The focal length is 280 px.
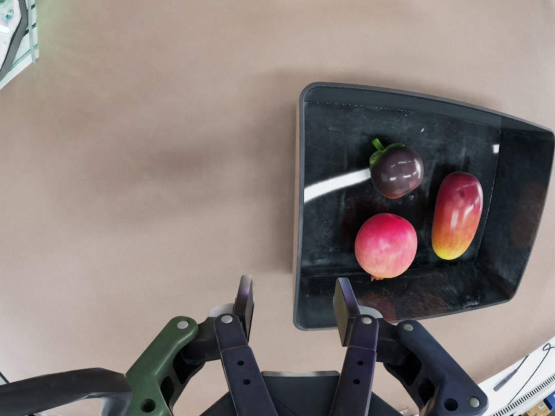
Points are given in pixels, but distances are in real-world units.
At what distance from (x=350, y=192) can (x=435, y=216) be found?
4.74 inches

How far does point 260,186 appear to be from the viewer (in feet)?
1.090

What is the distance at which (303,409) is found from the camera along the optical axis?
0.074 meters

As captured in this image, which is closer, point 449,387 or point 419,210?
point 449,387

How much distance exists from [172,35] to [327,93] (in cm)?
20.0

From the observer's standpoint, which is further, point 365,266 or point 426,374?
point 365,266

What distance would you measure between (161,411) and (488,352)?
28.76 inches

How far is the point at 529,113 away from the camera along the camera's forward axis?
0.299 metres

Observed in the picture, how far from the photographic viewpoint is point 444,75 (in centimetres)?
28.8

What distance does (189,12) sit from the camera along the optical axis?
0.861ft

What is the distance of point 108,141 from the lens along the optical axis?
0.307 metres

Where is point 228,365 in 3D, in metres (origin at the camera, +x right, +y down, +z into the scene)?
(-0.018, 0.056, 0.087)

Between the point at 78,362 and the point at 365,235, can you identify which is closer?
the point at 365,235

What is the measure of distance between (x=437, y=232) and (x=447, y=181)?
6.8 centimetres

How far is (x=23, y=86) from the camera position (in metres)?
0.269

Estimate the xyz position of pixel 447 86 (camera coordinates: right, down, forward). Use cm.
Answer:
(22.0, -16.1, 29.3)

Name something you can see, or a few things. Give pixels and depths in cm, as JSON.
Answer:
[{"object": "mangosteen", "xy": [404, 165], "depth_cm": 26.5}, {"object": "red pomegranate", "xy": [386, 233], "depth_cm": 28.6}]

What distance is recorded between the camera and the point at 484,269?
34.9 centimetres
